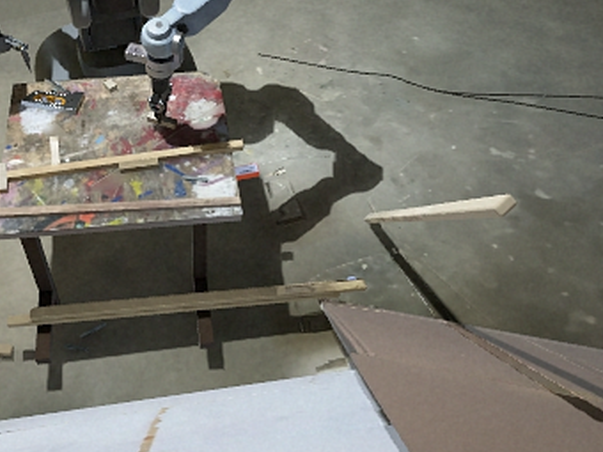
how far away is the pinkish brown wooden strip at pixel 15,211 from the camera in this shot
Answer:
The depth is 1.77 meters.
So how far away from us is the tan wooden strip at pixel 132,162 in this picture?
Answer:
It's 1.90 meters away.
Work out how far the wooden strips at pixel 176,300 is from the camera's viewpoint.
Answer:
About 2.02 meters from the camera.
